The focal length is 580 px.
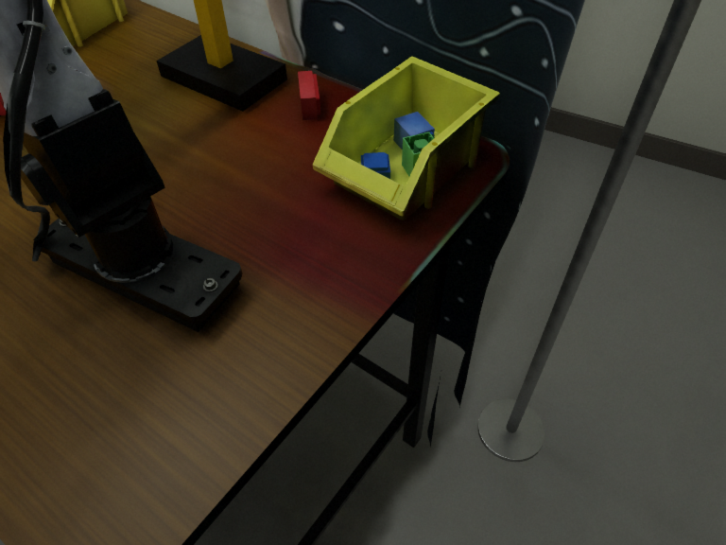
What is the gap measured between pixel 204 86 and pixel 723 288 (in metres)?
1.38

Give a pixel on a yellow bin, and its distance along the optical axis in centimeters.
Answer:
[459, 136], 61.0 centimeters

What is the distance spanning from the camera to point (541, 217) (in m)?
1.67

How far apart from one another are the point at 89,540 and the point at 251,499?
0.80 metres

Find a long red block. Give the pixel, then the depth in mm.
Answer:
(313, 104), 710 mm

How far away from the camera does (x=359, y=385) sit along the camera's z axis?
1.32m

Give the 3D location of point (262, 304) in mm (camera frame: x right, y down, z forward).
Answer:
(-93, 29, 538)

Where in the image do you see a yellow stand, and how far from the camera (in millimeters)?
(212,79), 745 millimeters

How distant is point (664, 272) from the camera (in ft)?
5.02

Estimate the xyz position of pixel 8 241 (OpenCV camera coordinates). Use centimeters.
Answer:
(-36.2, -3.1, 59.3)

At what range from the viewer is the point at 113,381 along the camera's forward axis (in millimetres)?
486

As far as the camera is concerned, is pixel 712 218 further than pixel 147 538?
Yes

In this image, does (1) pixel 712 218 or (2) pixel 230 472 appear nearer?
(2) pixel 230 472

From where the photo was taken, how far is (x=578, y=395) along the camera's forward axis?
129.8 cm

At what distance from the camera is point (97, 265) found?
0.52m

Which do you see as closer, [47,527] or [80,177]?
[47,527]

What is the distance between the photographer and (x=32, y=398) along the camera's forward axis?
477 mm

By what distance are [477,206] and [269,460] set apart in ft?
2.64

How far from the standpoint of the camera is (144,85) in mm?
781

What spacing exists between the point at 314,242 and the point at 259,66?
309mm
